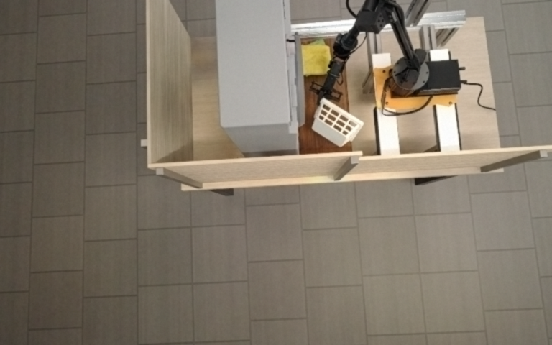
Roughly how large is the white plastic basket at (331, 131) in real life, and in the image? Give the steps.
Real size ≈ 14.5 cm
Edges: (315, 112), (354, 136)
Size in the image = √((354 - 315)² + (136 - 112)²) = 46 px
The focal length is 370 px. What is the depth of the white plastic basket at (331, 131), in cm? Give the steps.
Distance from the camera = focal length × real size / size in the image = 370 × 14.5 / 46 = 116.6 cm
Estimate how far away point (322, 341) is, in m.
1.967
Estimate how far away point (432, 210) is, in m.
2.024
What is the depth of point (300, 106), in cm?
94.0
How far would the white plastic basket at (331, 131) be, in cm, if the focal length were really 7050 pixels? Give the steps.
Distance from the camera = focal length × real size / size in the image = 7050 × 14.5 / 46 = 2222.3 cm
